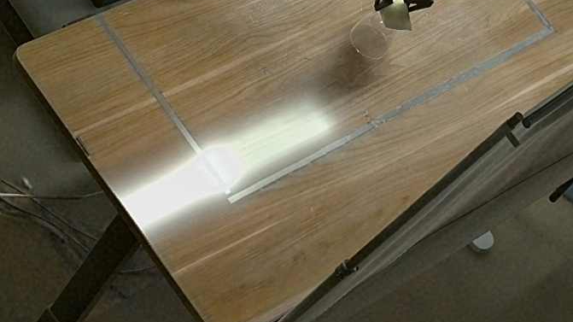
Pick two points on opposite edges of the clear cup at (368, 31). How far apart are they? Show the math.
Real size ≈ 9.2 cm
Edge pixels: (358, 21), (388, 51)
Size in the image = √((388 - 358)² + (51 - 21)²) = 42 px
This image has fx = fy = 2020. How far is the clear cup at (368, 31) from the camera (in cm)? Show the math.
Depth = focal length × real size / size in the image = 2020 × 9.2 / 42 = 442.5 cm
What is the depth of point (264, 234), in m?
4.05
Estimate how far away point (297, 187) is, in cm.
414.7
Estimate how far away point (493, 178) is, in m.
4.18
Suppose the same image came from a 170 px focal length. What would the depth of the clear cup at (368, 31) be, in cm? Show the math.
Depth = focal length × real size / size in the image = 170 × 9.2 / 42 = 37.2 cm
